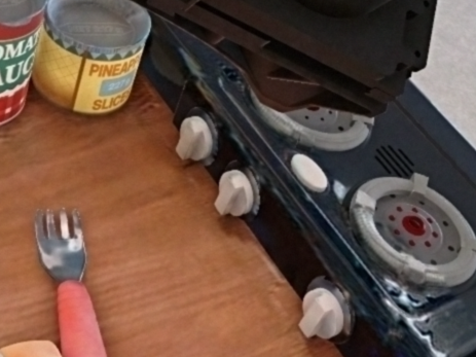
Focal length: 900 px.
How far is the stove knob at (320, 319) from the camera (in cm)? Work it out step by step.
Physical size ~ 2.9 cm
Endpoints: (319, 337), (323, 288)
Apparent size = sqrt((323 - 319)**2 + (337 - 288)**2) = 49 px
Depth = focal length * physical size / apparent size = 900 * 2.9 / 49 = 53.3 cm
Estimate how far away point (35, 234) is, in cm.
50.0
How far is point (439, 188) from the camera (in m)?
0.58
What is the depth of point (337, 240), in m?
0.52
